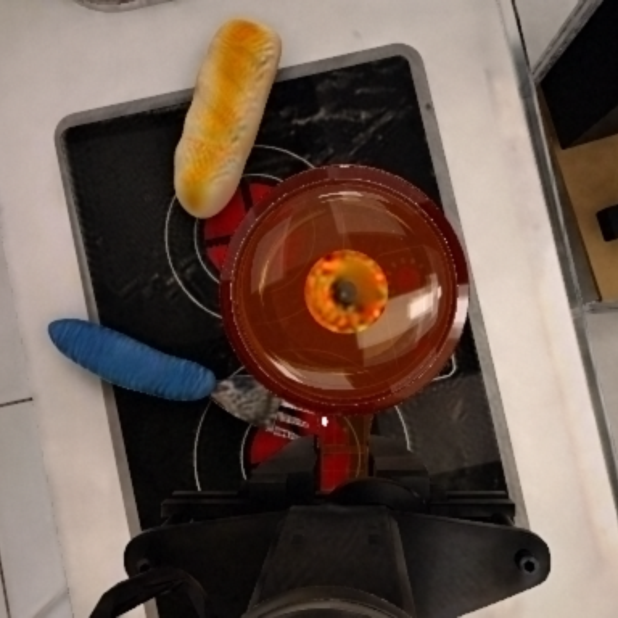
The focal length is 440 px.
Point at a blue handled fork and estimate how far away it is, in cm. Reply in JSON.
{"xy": [164, 377], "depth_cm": 20.8}
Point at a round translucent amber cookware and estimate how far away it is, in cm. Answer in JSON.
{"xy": [350, 311], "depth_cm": 13.3}
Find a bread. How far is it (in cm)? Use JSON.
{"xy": [206, 169], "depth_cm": 20.1}
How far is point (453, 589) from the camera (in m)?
0.105
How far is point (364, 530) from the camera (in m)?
0.097
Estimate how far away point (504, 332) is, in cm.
22.6
